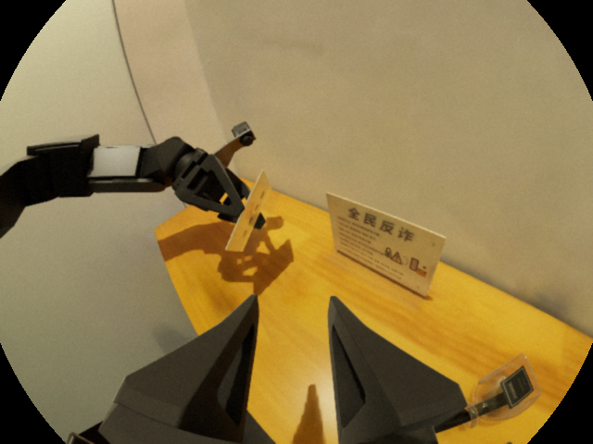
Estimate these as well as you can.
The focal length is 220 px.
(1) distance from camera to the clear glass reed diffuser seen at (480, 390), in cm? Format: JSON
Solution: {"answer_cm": 10.3}
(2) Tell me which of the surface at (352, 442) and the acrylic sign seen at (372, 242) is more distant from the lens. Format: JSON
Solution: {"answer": "acrylic sign seen at (372, 242)"}
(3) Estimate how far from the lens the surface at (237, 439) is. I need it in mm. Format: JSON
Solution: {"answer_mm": 54}
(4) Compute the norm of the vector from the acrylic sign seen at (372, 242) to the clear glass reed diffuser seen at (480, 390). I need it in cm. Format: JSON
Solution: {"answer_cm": 20.6}
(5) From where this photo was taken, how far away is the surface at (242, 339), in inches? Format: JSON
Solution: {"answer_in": 2.8}
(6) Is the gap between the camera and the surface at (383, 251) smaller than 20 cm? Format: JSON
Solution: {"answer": false}
